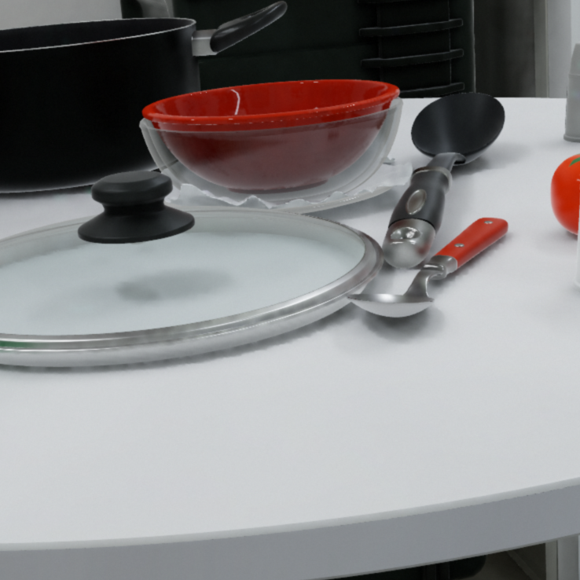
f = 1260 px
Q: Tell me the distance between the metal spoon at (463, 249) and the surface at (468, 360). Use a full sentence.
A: A string stretched from the metal spoon at (463, 249) to the surface at (468, 360) would measure 138 mm.
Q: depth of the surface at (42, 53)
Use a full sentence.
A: In camera coordinates, the surface at (42, 53) has a depth of 868 mm.
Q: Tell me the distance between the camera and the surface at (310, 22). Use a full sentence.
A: The image puts the surface at (310, 22) at a depth of 1393 mm.
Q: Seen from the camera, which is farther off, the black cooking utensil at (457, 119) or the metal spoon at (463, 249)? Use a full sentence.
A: When the black cooking utensil at (457, 119) and the metal spoon at (463, 249) are compared by camera distance, the farther is the black cooking utensil.
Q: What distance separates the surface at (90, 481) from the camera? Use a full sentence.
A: Along the camera's viewing axis, the surface at (90, 481) is 425 mm out.
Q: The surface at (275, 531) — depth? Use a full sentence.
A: From where the picture was taken, the surface at (275, 531) is about 384 mm away.
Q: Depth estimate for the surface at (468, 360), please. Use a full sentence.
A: From the lens, the surface at (468, 360) is about 510 mm away.
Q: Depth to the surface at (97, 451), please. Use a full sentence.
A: In camera coordinates, the surface at (97, 451) has a depth of 449 mm.
